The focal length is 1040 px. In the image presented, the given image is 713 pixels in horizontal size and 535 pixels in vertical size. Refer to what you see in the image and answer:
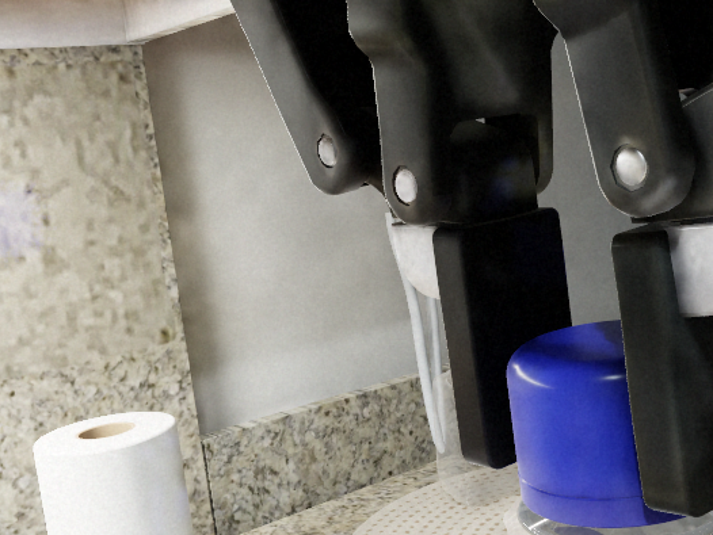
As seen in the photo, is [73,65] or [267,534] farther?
[267,534]

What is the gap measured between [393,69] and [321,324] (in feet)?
3.130

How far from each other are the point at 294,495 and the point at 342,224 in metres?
0.286

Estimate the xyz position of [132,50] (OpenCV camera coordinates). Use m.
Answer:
(-0.201, -0.195, 0.945)

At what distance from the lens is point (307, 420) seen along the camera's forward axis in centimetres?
106.5

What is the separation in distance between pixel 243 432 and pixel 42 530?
0.676 ft

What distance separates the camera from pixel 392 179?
0.505 feet

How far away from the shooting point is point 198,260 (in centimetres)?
101.1

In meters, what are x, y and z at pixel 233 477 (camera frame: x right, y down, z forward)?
(-0.119, 0.205, 1.017)

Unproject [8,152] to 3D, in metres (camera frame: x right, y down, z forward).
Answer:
(-0.290, -0.096, 0.884)

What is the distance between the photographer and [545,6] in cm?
11.9

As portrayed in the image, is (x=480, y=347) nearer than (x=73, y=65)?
Yes

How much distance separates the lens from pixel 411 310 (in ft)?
3.667

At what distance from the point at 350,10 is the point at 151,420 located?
72.1 centimetres

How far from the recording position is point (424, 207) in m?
0.149

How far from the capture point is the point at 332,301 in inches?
43.46

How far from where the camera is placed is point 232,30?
102.6cm

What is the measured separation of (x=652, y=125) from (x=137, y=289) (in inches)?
34.32

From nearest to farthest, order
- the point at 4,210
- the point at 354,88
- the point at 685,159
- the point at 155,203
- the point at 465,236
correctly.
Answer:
1. the point at 685,159
2. the point at 465,236
3. the point at 354,88
4. the point at 4,210
5. the point at 155,203

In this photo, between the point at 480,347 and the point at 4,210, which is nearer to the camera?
the point at 480,347

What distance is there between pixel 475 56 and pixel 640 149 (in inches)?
1.54

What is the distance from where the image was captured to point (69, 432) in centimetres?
82.7

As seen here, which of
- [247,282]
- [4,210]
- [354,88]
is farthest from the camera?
[247,282]
